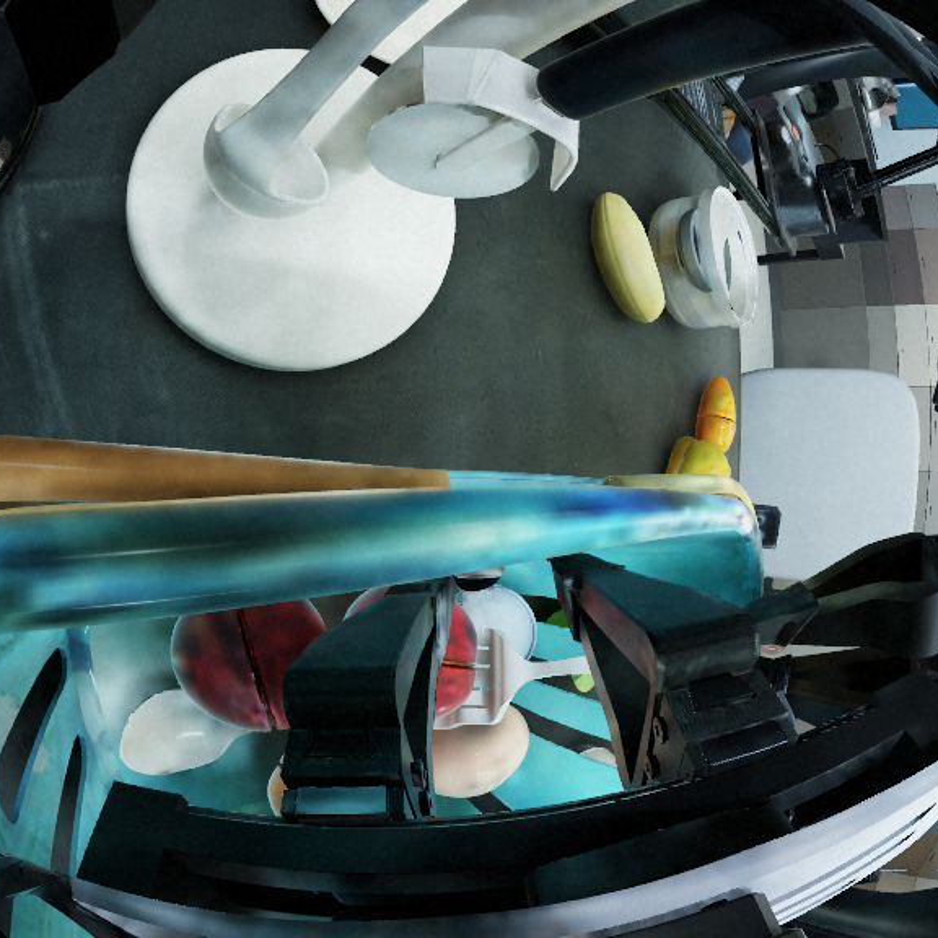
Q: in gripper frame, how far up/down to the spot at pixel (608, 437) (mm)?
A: 13 millimetres down
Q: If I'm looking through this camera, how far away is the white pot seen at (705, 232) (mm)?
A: 295 millimetres
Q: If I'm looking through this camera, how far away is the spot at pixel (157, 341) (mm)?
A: 122 millimetres
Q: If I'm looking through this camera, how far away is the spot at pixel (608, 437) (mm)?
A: 308 millimetres
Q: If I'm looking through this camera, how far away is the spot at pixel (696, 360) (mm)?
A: 407 millimetres
